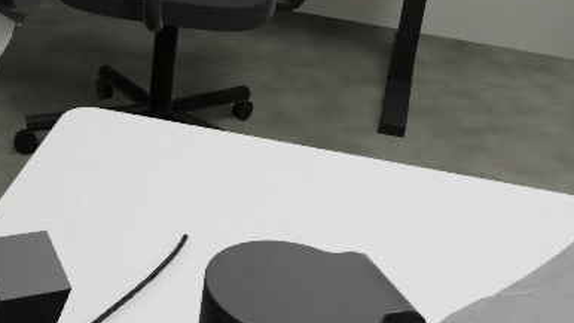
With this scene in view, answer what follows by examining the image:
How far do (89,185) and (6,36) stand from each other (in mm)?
463

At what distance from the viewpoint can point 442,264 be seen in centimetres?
112.3

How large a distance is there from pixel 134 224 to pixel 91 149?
15.1 centimetres

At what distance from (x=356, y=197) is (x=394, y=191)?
4.8 cm

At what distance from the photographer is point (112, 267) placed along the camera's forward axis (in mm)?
1042

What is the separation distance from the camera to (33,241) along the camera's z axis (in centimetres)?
38.9

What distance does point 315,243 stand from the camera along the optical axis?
44.27 inches

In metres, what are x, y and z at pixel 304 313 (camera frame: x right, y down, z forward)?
(0.005, 0.046, 0.351)

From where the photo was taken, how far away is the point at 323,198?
3.944 feet

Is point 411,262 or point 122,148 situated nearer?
point 411,262

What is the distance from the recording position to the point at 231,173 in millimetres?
1223

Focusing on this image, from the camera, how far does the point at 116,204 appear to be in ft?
3.730

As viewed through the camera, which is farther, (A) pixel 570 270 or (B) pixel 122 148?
(B) pixel 122 148

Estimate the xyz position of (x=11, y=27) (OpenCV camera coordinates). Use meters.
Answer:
(-0.171, -0.083, 0.714)

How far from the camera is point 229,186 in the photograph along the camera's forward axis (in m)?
1.198

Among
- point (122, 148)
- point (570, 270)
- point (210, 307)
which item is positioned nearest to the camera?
point (210, 307)

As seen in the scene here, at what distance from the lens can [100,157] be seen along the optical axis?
1.216m

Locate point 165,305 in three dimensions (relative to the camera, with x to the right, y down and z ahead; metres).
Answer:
(-0.105, 0.125, 1.002)

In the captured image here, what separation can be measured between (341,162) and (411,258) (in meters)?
0.187

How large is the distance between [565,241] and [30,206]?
1.760ft

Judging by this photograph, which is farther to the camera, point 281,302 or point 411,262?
point 411,262

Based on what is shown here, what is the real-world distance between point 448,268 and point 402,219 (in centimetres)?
9.0

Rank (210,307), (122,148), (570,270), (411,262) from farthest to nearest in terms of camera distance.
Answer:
(122,148), (411,262), (570,270), (210,307)
